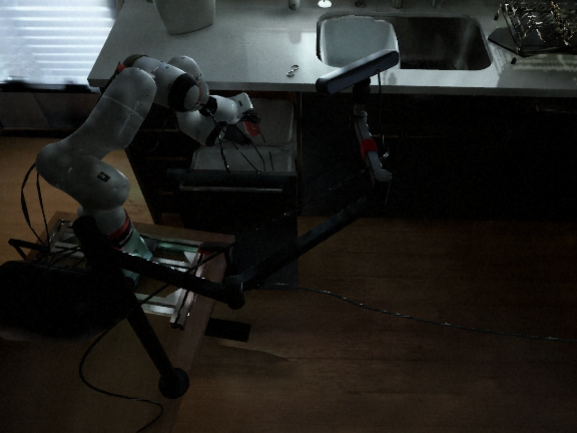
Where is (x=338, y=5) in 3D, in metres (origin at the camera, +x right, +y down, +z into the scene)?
(0.215, -0.912, 2.054)

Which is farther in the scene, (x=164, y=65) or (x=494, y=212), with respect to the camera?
(x=494, y=212)

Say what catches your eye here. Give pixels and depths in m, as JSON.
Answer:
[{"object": "cabinet door", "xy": [420, 169], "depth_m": 2.071}]

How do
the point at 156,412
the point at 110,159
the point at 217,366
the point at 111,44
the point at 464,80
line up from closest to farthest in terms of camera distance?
the point at 156,412 → the point at 464,80 → the point at 111,44 → the point at 217,366 → the point at 110,159

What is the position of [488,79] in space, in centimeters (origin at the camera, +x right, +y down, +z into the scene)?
(73.5, -50.3, 172.2)

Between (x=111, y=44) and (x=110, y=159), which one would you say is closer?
(x=111, y=44)

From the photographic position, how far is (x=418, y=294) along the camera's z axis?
2.208 meters

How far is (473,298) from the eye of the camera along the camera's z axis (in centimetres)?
218.7

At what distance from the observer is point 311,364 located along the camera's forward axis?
6.626ft

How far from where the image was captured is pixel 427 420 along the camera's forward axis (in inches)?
73.48

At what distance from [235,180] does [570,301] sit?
168.6 cm

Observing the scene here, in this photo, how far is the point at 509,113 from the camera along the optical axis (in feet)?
5.908

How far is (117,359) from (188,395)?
75.5 centimetres

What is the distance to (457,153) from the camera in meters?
1.983

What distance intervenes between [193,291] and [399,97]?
1.301 m

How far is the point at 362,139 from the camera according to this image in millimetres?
857

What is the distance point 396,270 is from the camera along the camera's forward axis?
90.19 inches

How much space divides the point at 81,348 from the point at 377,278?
4.500 ft
